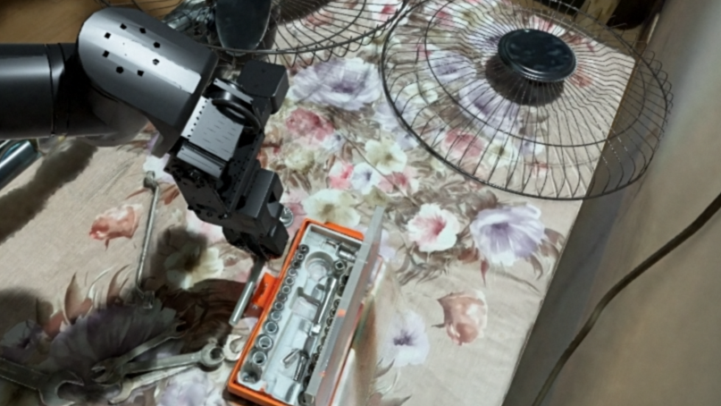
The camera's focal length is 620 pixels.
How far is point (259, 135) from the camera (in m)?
0.620
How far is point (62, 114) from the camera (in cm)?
47.7
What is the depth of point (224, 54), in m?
1.039
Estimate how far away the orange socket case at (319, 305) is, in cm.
78.4
